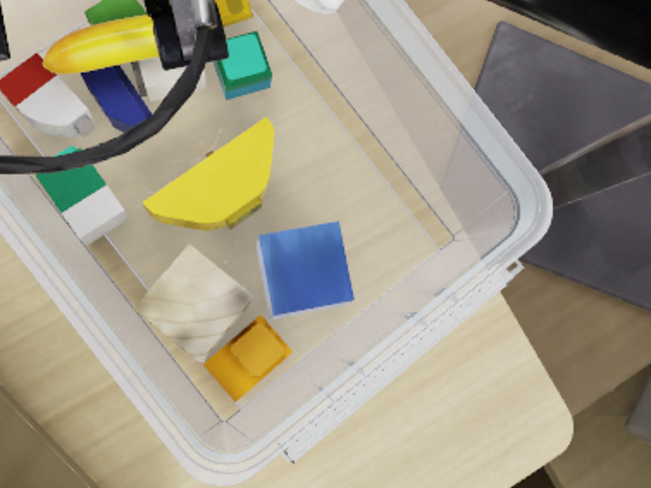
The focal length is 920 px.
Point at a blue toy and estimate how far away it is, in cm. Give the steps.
Location: (291, 280)
Edge pixels: (262, 278), (345, 261)
Apparent size = sqrt((345 - 262)^2 + (278 - 261)^2) = 85 px
Real size ≈ 5.3 cm
Distance from the camera = focal length * real size / apparent size = 920 * 5.3 / 85 = 57.4 cm
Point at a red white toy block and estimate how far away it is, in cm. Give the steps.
Location: (33, 102)
Edge pixels: (15, 68), (76, 135)
Apparent size = sqrt((76 - 15)^2 + (135 - 68)^2) = 91 px
Real size ≈ 5.5 cm
Distance from the camera = focal length * real size / apparent size = 920 * 5.5 / 91 = 55.6 cm
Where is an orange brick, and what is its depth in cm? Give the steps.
Location: (241, 376)
Edge pixels: (219, 383), (277, 332)
Apparent size = sqrt((277 - 219)^2 + (383 - 332)^2) = 77 px
Real size ≈ 4.9 cm
Distance from the camera = focal length * real size / apparent size = 920 * 4.9 / 77 = 58.5 cm
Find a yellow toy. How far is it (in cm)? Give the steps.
Location: (133, 42)
Edge pixels: (94, 26), (103, 68)
Apparent size = sqrt((103 - 94)^2 + (68 - 26)^2) = 43 px
Real size ≈ 2.6 cm
Distance from the camera = focal length * real size / apparent size = 920 * 2.6 / 43 = 55.6 cm
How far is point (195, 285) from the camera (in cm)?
55.4
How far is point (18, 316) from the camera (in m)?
0.583
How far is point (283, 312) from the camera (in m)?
0.562
